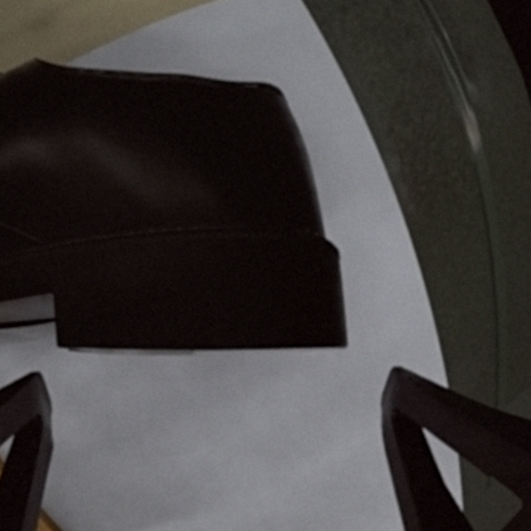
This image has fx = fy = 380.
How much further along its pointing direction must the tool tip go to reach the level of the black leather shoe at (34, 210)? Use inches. 0.6 in
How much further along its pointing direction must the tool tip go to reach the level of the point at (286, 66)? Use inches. 5.0 in
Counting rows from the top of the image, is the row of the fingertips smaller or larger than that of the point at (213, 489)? smaller
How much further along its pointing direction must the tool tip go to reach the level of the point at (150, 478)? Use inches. 2.5 in
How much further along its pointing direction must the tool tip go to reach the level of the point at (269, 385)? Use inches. 3.3 in
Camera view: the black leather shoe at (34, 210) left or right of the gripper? left
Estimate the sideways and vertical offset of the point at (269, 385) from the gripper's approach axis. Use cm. 3.2 cm right and 7.3 cm down
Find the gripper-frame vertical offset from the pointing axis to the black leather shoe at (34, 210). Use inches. 1.9 in up
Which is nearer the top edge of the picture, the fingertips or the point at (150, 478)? the fingertips
